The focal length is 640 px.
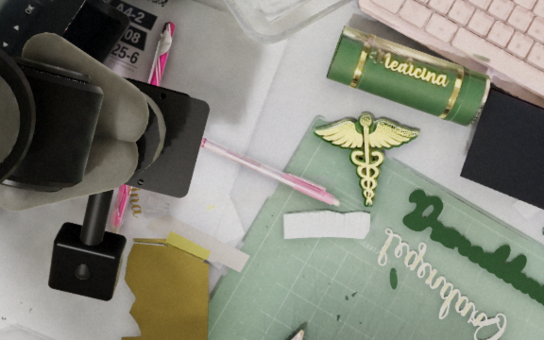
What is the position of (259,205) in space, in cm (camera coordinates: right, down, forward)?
(-1.0, 2.9, 53.0)

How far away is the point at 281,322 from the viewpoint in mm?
517

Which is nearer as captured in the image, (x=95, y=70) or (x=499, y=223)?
(x=95, y=70)

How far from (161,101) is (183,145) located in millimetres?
31

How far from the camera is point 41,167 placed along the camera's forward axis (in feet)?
0.944

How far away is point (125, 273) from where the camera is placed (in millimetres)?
516

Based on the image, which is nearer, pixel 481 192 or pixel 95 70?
pixel 95 70

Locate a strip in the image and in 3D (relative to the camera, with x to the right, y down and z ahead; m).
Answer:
[185, 233], at (-0.070, 0.052, 0.521)

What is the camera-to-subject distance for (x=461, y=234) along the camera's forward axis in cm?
53.2

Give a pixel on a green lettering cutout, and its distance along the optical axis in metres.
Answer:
(455, 238), 0.529 metres

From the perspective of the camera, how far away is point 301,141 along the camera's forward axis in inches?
21.20

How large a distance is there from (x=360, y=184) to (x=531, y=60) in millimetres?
176

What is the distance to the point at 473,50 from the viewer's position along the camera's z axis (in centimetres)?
53.6

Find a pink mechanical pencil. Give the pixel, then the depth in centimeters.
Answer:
(297, 181), 52.3 centimeters

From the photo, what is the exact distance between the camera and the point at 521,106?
511 millimetres

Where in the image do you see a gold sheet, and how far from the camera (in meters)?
(178, 307), 0.513 meters

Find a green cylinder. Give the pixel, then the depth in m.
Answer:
[459, 88], 0.503 m

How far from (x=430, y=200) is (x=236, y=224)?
6.33 inches

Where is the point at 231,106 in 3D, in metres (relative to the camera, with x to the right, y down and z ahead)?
(-0.034, -0.053, 0.538)

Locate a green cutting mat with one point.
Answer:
(316, 301)

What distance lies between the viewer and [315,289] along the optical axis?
521 mm

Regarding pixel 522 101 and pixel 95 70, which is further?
pixel 522 101

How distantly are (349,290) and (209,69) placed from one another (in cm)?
21.7
